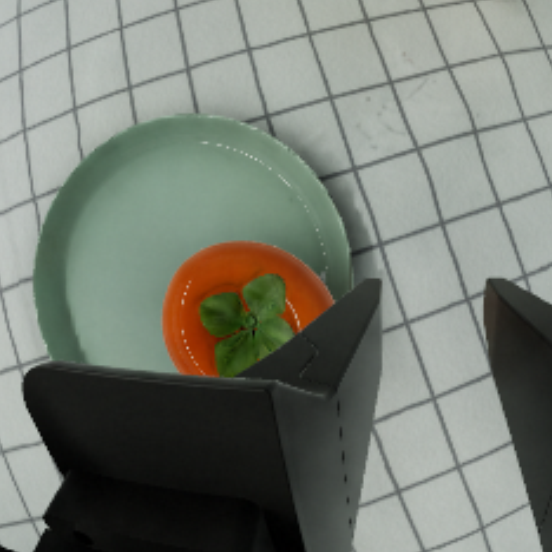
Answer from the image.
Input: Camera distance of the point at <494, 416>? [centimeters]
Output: 26.4cm
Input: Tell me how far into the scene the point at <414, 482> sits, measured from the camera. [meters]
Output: 0.265m
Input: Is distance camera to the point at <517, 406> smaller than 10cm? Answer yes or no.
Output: Yes
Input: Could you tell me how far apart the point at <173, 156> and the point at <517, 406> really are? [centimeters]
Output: 24.3cm
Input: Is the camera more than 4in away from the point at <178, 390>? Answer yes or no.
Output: No
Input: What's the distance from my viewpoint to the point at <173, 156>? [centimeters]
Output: 27.9cm
